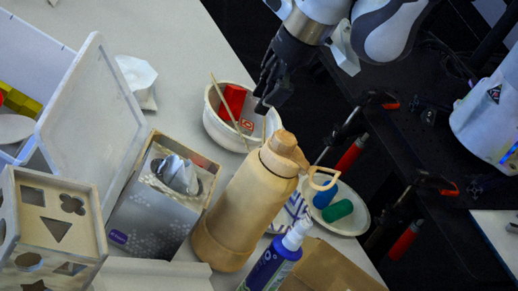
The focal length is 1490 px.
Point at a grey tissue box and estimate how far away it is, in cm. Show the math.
Location: (142, 219)
Opposite edges: (130, 255), (188, 158)
Size in pixels = √((188 − 130)² + (255 − 158)²) = 113 px
True size ≈ 17.4 cm
Distance from the camera = focal length × true size ÷ size in pixels = 1490 × 17.4 ÷ 113 = 229.4 cm
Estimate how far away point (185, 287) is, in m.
2.266
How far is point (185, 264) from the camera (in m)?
2.282
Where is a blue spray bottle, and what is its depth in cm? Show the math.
Location: (279, 251)
Opposite edges: (259, 258), (285, 278)
Size in pixels = √((285 − 259)² + (278 − 258)²) = 33 px
True size ≈ 5.0 cm
Distance from the camera = focal length × true size ÷ size in pixels = 1490 × 5.0 ÷ 33 = 225.8 cm
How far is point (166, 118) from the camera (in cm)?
258.5
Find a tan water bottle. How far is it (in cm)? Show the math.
Location: (252, 203)
Opposite edges: (219, 196), (266, 229)
Size in pixels = √((266 − 219)² + (229 − 196)²) = 57 px
True size ≈ 8.9 cm
Distance from the camera = focal length × true size ÷ size in pixels = 1490 × 8.9 ÷ 57 = 232.6 cm
